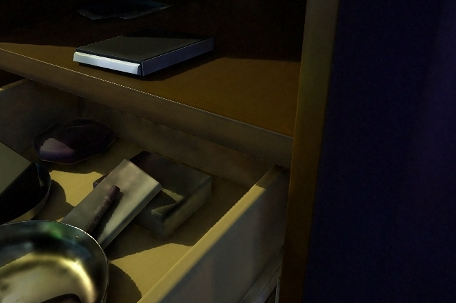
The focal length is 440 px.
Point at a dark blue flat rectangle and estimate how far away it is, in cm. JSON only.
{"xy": [94, 9], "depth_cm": 50.0}
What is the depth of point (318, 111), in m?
0.226
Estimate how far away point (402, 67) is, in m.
0.379
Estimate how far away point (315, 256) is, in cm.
28.0
